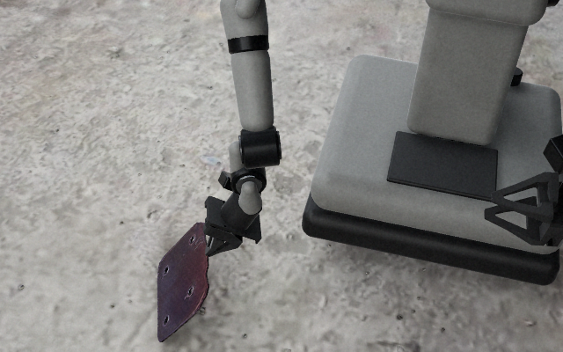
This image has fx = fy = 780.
viewer distance to the dark maroon metal plate at pixel x=195, y=265 (meters) ... 1.40
distance camera to point x=114, y=245 (meters) ... 1.56
lens-to-point x=206, y=252 distance (meters) ... 1.38
point x=494, y=348 camera depth (meters) ... 1.42
distance camera to point x=389, y=304 (meters) ... 1.48
which farther point x=365, y=38 or point x=429, y=295 ... point x=365, y=38
depth of point x=358, y=17 (meters) ... 2.26
point x=114, y=245 distance from point x=429, y=295 (meters) ... 0.63
